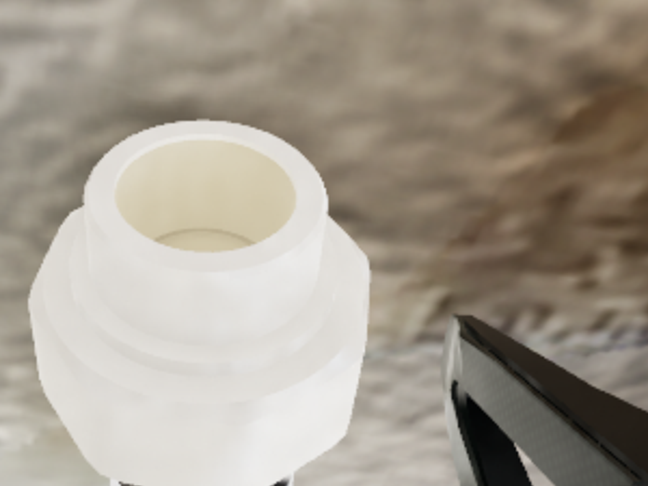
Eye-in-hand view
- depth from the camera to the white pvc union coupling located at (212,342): 13.8 cm
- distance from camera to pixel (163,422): 13.6 cm
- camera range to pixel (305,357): 14.4 cm
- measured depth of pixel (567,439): 11.2 cm
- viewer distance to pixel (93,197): 13.7 cm
